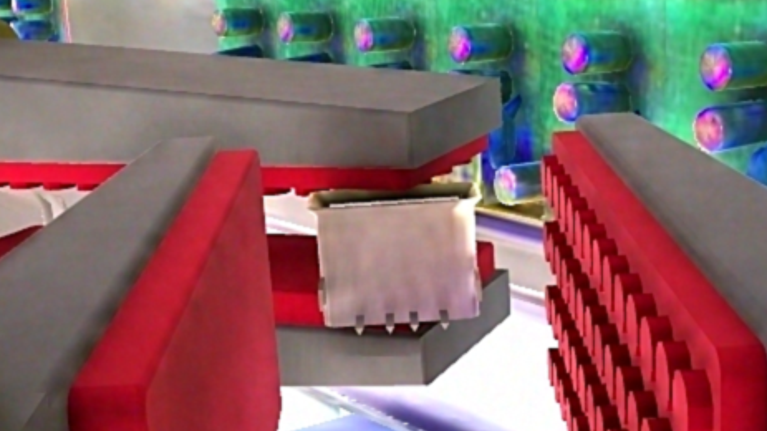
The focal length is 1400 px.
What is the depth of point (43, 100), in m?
0.128
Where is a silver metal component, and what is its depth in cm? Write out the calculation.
Pixel: (368, 232)
Endpoints: (319, 263), (475, 254)
Size in the image = sqrt((475 - 319)^2 + (263 - 254)^2) = 156 px
Physical size ≈ 1.3 cm
Depth = focal length * physical size / size in the image = 1400 * 1.3 / 156 = 11.7 cm
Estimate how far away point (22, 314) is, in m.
0.062
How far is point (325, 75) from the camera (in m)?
0.134
